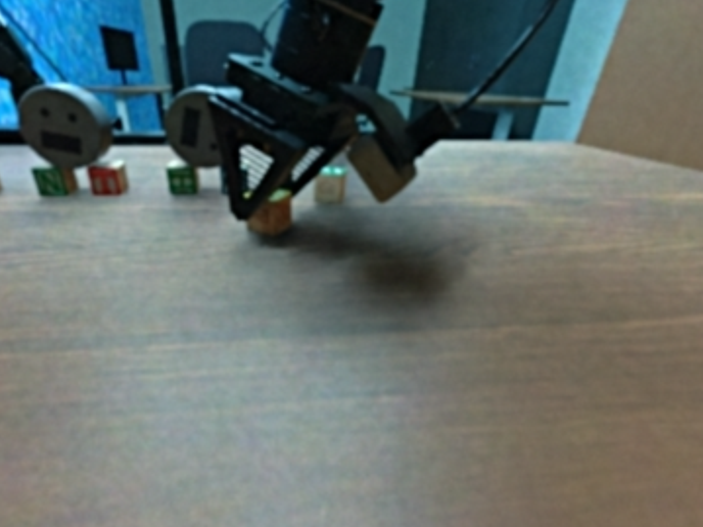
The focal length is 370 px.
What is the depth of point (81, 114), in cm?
34.9
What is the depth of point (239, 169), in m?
0.26
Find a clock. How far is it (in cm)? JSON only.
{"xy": [69, 142], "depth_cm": 35.9}
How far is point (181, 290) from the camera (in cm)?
22.4
